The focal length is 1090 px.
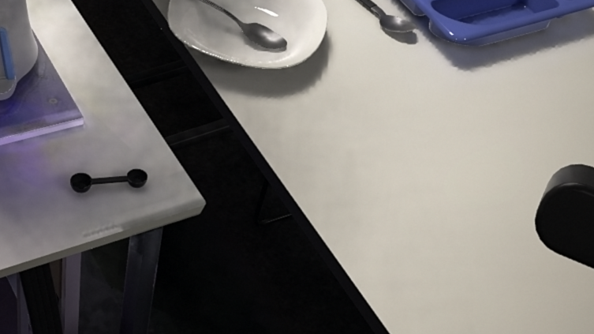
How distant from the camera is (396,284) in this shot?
3.987 feet

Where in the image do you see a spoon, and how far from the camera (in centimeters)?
(394, 25), 155.1 centimeters

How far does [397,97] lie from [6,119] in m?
0.51

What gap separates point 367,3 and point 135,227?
55.7 cm

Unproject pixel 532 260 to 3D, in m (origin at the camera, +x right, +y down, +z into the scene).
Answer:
(0.271, 0.107, 1.275)

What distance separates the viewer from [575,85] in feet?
4.99

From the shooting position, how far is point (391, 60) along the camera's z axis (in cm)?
149.6

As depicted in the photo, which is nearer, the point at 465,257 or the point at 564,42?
the point at 465,257

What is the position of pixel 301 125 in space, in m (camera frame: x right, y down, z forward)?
(0.006, -0.053, 1.374)

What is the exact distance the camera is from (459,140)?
1.40m

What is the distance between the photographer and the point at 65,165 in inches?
48.45

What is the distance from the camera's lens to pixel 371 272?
1.22 metres

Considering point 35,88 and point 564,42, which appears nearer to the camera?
point 35,88

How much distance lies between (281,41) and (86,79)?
0.28 m

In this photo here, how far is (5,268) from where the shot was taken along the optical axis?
44.09 inches

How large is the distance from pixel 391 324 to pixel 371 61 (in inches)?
17.28

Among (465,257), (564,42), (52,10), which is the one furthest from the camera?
(564,42)

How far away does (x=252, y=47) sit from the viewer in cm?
146.1
